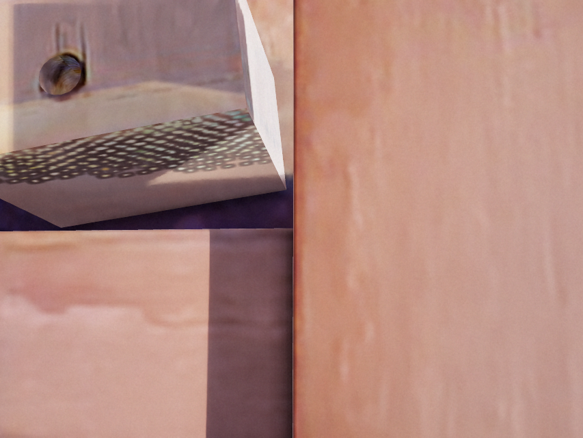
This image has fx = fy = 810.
Say the depth of point (24,418). Use inches.
Roughly 6.1 in.
Which is closest to the camera between point (272,378) and point (204,39)?
Point (272,378).
What's the depth of point (189,102) in this frame, in inches?
Roughly 9.1 in.
Need depth of point (344,245) from the camera. Use inches.
Roughly 5.5 in.
